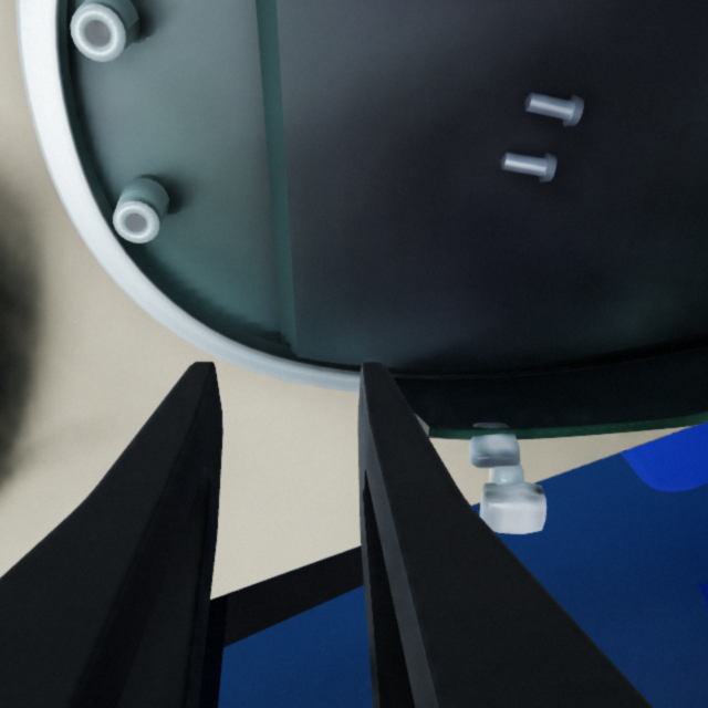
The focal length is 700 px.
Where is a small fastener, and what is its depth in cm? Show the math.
Pixel: (558, 108)
Edges: (525, 107), (582, 111)
Apparent size = √((582 - 525)² + (111 - 107)²) = 57 px
Actual size ≈ 1.0 cm
Distance = focal length · actual size / apparent size = 700 · 1.0 / 57 = 12.3 cm
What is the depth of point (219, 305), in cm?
16.6
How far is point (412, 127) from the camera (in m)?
0.14
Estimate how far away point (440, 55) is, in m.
0.13
